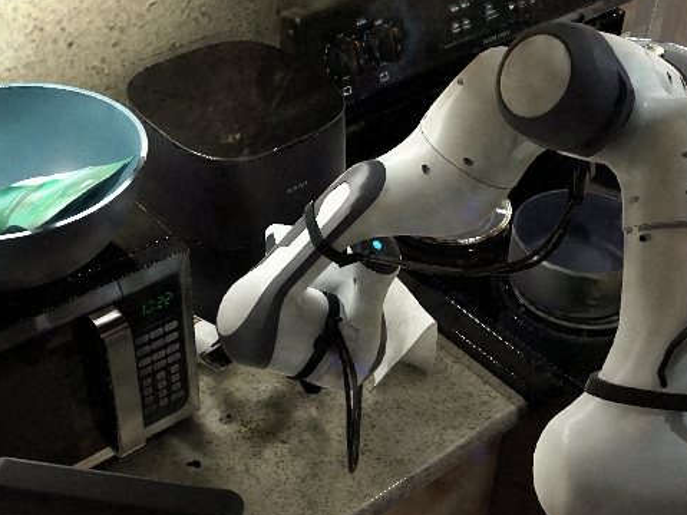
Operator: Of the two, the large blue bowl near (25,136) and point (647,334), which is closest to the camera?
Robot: point (647,334)
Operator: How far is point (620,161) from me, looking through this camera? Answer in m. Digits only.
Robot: 0.87
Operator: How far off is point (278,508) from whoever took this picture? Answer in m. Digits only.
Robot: 1.24
